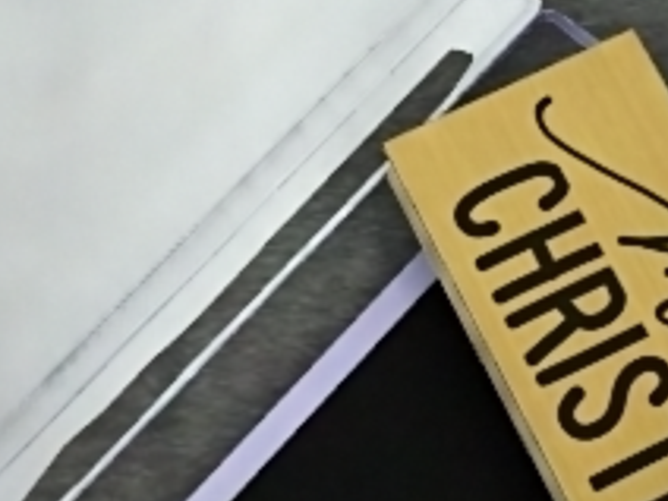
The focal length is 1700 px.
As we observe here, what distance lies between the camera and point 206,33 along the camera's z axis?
31.3 centimetres

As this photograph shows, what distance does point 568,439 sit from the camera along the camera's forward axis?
28.7 cm

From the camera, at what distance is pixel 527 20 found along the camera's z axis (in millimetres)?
342

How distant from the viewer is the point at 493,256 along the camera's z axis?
299mm

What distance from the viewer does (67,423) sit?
32.3cm

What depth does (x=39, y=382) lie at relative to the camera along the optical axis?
1.044 feet

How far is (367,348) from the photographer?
1.049 ft
